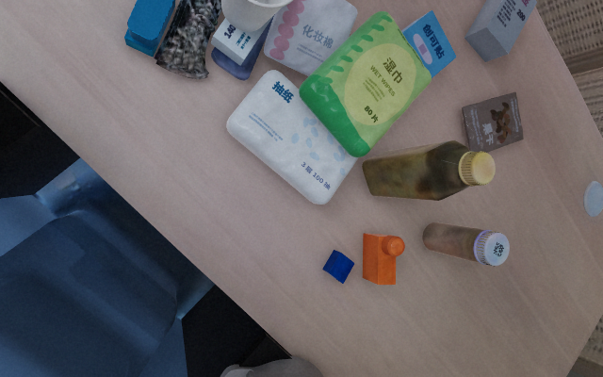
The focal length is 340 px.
1. Judge whether the brown snack packet at (494, 119) lies more than 26 centimetres away from the camera. Answer yes or no.
yes
2. Depth estimate for point (313, 368), please. Roughly is fine. Say it as you would aloud.
forty-three centimetres
3. distance from camera to the bottle at (412, 174)? Roughly is fine. Say it as you would aloud.
thirty-eight centimetres
